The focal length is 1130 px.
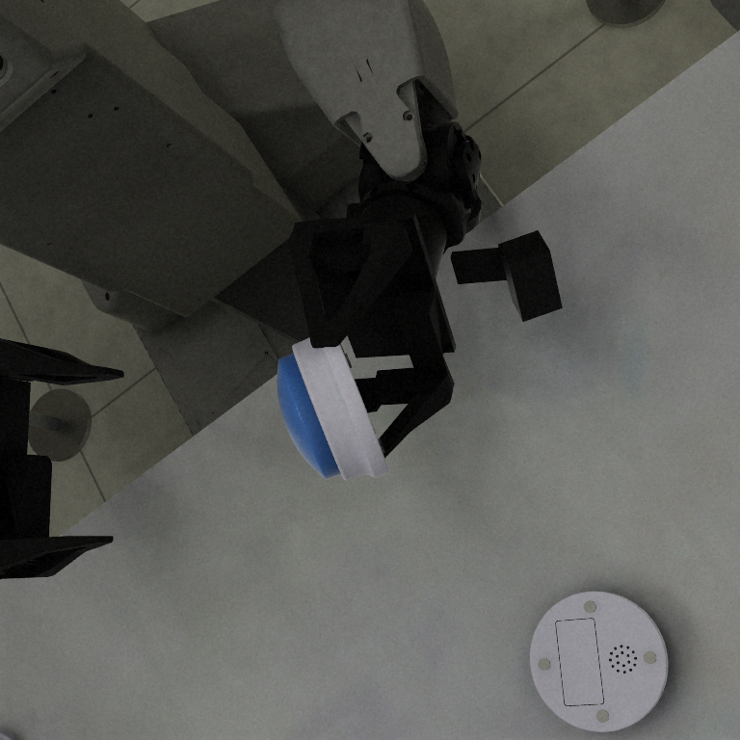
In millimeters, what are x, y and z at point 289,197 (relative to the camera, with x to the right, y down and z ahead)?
(-95, -203, 1325)

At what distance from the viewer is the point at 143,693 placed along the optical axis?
0.886 m

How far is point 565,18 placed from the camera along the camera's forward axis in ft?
5.490

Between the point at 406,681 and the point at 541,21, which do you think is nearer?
the point at 406,681

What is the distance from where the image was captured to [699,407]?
772 mm

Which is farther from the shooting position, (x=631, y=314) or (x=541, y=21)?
(x=541, y=21)

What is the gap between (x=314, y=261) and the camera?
0.617m

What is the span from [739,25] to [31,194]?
0.692 m

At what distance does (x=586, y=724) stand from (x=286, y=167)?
33.28 inches

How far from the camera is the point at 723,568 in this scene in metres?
0.746

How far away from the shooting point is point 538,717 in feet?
2.532

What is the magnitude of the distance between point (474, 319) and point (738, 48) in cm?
27.1

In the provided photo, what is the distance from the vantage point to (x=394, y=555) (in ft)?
2.729

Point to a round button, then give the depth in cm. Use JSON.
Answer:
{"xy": [596, 657], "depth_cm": 72.3}

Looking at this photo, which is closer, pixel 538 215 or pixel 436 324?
pixel 436 324

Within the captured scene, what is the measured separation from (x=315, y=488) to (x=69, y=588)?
0.764ft

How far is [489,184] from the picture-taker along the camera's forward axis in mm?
1667

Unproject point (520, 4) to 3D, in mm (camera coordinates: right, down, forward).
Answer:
(228, -553, 1705)
